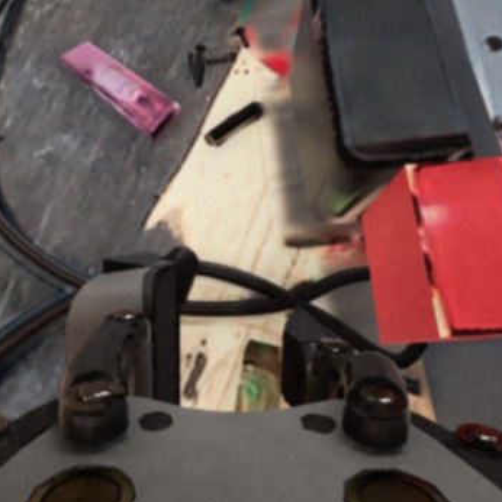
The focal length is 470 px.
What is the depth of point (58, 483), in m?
0.060
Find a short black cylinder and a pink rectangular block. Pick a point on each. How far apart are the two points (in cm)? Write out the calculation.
Short black cylinder: at (241, 116), depth ≈ 23.2 cm
Pink rectangular block: at (137, 105), depth ≈ 22.8 cm
Difference in the image plane ≈ 5.2 cm
Depth difference = 23.2 - 22.8 = 0.4 cm
Total distance = √(difference in the image plane² + depth difference²) = √(5.2² + 0.4²) = 5.2 cm
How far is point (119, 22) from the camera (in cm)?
25.5
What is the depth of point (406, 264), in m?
0.137
